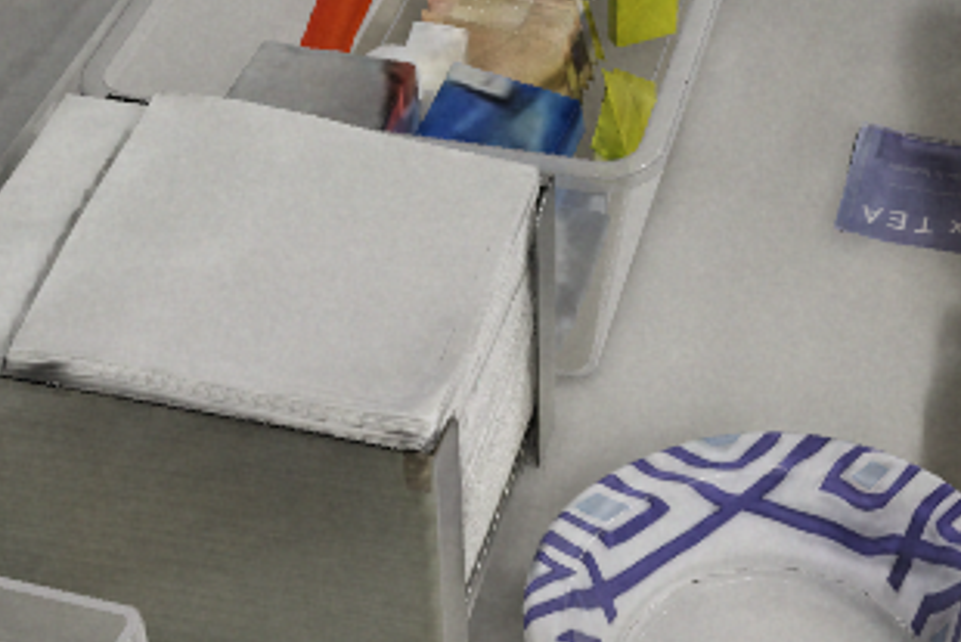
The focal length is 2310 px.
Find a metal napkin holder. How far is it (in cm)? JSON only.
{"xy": [234, 593], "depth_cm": 70.0}
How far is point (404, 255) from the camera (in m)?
0.69
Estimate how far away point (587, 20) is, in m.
0.98
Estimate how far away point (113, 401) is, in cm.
65.7
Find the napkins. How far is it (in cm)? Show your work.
Pixel: (401, 262)
Edges: (74, 228), (486, 310)
Span in the image = √((486 − 74)² + (310 − 228)²) = 420 px
Real span ≈ 12.5 cm
Distance = focal length × real span ÷ span in the image = 2310 × 12.5 ÷ 420 = 68.8 cm
